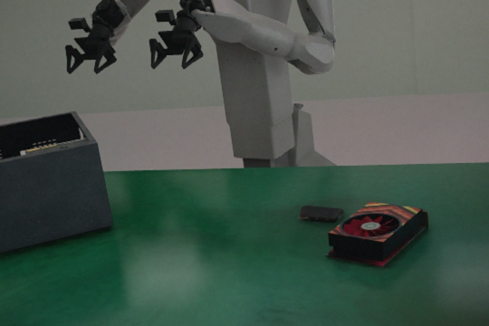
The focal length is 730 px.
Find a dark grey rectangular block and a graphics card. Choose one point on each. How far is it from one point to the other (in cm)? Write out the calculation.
Dark grey rectangular block: at (321, 212), depth ≈ 138.2 cm
Graphics card: at (370, 234), depth ≈ 120.4 cm
Difference in the image plane ≈ 7.8 cm
Depth difference = 138.2 - 120.4 = 17.8 cm
Distance = √(difference in the image plane² + depth difference²) = √(7.8² + 17.8²) = 19.4 cm
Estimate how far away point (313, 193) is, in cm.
151.2
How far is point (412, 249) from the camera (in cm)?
120.8
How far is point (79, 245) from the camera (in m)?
1.381
